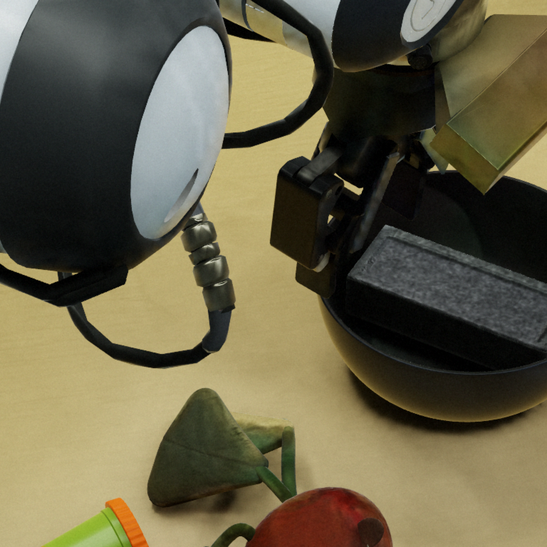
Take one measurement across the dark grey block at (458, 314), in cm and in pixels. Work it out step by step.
Physical span ≈ 5.7 cm
Edge pixels: (445, 351), (479, 259)
Apparent span = √((479 − 445)² + (351 − 259)²) = 98 px
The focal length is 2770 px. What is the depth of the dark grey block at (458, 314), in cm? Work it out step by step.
Distance from the camera = focal length × physical span ÷ apparent span = 2770 × 5.7 ÷ 98 = 161.1 cm
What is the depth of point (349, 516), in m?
1.404
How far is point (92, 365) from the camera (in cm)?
159.3
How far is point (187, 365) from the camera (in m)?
1.594
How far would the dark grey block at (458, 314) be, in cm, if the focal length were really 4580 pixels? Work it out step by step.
Distance from the camera = focal length × physical span ÷ apparent span = 4580 × 5.7 ÷ 98 = 266.4 cm
